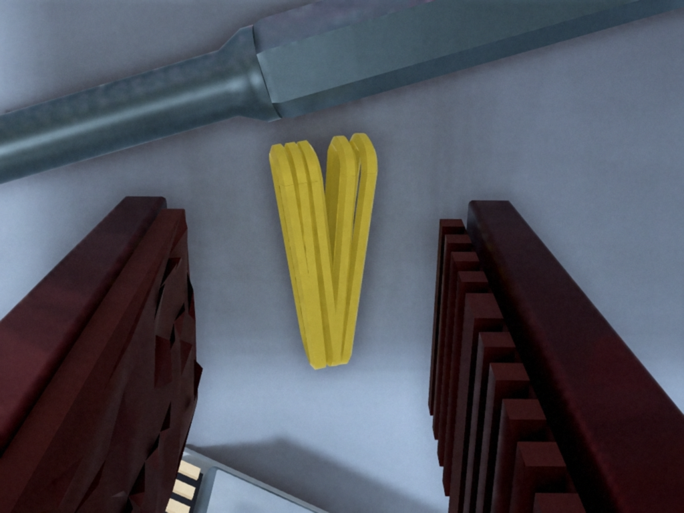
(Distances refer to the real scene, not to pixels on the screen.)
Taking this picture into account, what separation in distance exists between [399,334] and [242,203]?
0.079 ft

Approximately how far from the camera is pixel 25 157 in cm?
7.6

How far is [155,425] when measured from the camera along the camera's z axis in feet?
0.198

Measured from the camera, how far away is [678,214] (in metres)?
0.086

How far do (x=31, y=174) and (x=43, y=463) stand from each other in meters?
0.047

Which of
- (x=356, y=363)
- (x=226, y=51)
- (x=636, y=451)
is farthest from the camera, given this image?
(x=356, y=363)

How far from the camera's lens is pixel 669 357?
0.093m

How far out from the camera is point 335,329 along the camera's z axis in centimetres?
8.0

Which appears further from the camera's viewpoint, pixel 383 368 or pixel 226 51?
pixel 383 368

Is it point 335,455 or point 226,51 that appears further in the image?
point 335,455

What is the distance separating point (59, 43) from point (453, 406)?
2.10 inches

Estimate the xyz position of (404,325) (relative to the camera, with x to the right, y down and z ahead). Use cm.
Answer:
(0.7, 0.8, 9.2)

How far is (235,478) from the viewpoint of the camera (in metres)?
0.096

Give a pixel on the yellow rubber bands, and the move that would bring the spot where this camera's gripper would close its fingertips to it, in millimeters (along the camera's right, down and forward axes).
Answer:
[338, 266], offset (2, -4, 0)

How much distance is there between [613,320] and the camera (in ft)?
0.300

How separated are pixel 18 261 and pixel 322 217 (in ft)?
0.127

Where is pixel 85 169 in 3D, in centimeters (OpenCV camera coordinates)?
(-2.8, -0.9, 8.5)

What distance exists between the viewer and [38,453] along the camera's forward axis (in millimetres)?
38
